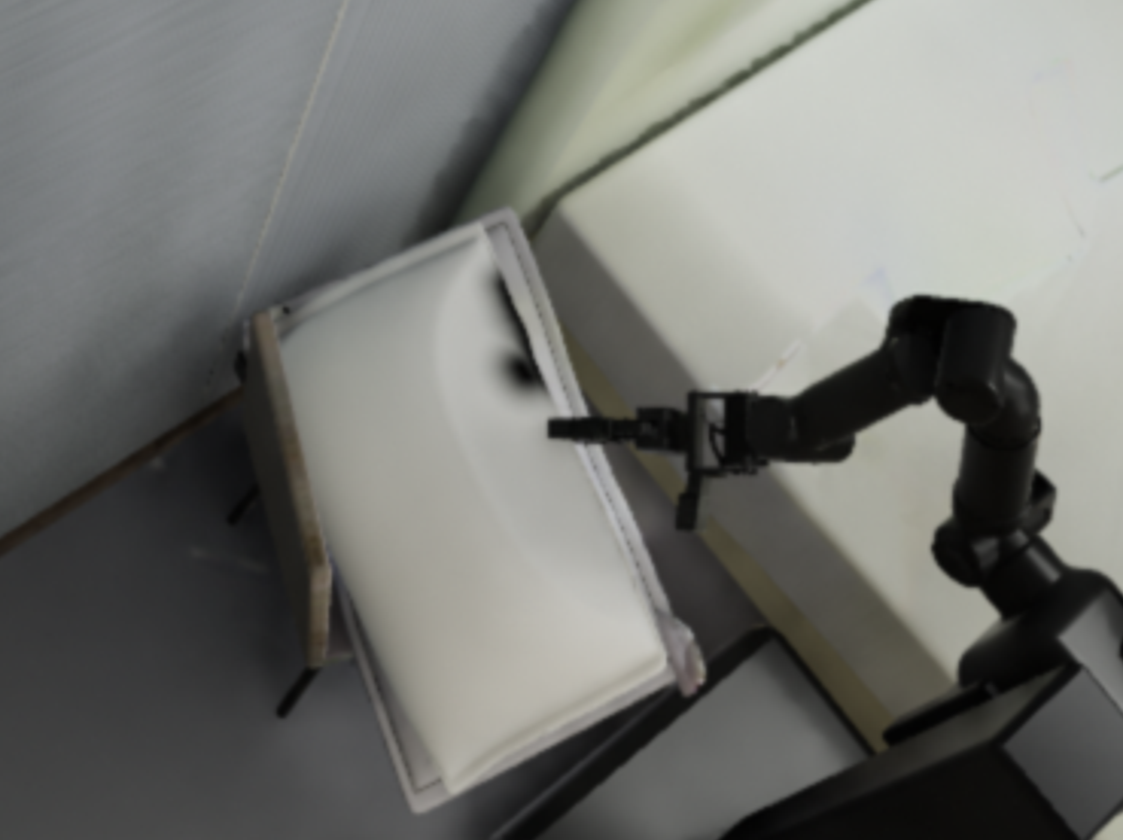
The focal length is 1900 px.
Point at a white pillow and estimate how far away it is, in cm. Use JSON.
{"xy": [418, 509], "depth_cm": 238.3}
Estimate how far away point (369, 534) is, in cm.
241.5
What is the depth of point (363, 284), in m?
2.590
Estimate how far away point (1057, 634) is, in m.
2.207
